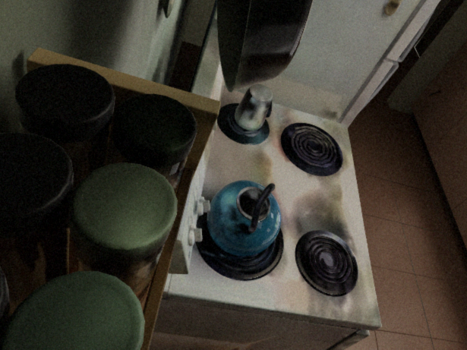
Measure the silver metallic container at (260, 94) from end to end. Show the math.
Real span: about 15.8 cm
Opposite edges: (243, 128), (267, 87)
Span in pixels = sqrt((267 - 243)^2 + (128 - 87)^2) = 48 px
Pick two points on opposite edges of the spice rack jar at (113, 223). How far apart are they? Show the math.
Real span: about 3.8 cm
Opposite edges: (69, 206), (164, 243)
Span in pixels = sqrt((164 - 69)^2 + (243 - 206)^2) = 102 px
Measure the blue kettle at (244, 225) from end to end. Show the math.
Real span: about 19.0 cm
Opposite edges: (244, 179), (244, 255)
Span in pixels = 255 - 179 = 76 px
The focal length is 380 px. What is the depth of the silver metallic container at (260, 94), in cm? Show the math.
Distance = focal length * real span / span in pixels = 380 * 15.8 / 48 = 125.1 cm
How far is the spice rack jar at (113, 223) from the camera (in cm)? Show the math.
Distance = focal length * real span / span in pixels = 380 * 3.8 / 102 = 14.2 cm
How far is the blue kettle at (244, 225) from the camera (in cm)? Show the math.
Distance = focal length * real span / span in pixels = 380 * 19.0 / 76 = 95.0 cm
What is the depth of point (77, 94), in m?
0.176
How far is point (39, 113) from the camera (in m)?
0.160
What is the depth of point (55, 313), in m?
0.119
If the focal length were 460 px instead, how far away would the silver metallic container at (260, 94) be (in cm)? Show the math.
Distance = focal length * real span / span in pixels = 460 * 15.8 / 48 = 151.4 cm
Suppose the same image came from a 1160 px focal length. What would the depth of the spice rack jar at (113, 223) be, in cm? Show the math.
Distance = focal length * real span / span in pixels = 1160 * 3.8 / 102 = 43.2 cm
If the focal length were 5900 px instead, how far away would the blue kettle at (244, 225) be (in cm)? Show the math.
Distance = focal length * real span / span in pixels = 5900 * 19.0 / 76 = 1475.0 cm
